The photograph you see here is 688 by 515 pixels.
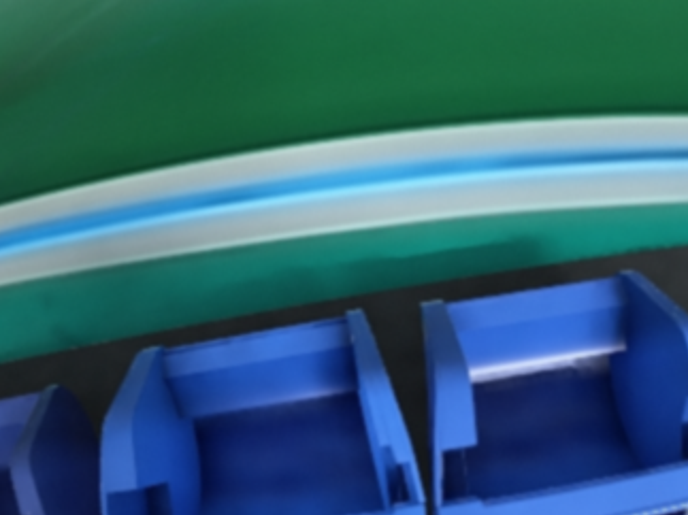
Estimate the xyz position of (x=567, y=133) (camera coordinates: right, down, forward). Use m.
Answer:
(0.089, -0.051, 0.252)

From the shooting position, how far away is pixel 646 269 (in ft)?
0.733

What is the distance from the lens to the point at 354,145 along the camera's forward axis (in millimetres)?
255

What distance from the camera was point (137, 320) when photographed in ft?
0.765

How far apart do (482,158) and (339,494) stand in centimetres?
13.6

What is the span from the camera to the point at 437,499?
0.474 ft

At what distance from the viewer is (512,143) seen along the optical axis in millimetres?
251

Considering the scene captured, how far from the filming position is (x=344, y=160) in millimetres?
253

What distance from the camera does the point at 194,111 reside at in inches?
10.80

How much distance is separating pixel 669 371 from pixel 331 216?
13.0 cm

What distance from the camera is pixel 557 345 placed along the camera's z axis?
0.188m

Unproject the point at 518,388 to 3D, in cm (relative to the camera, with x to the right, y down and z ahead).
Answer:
(5.6, 3.9, 20.2)

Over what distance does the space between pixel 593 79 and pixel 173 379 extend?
21.1 centimetres

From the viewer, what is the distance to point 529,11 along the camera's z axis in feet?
0.933

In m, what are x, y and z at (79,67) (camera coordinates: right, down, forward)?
(-0.123, -0.097, 0.295)
